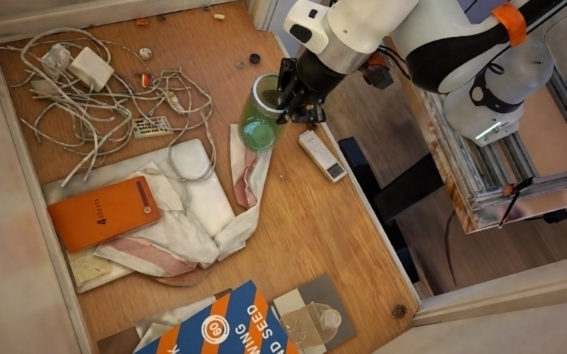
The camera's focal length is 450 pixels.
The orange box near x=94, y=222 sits 81 centimetres from the camera.
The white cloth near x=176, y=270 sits 81 centimetres from the camera.
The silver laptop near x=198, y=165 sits 93 centimetres from the camera.
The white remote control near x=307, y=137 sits 102 centimetres from the camera.
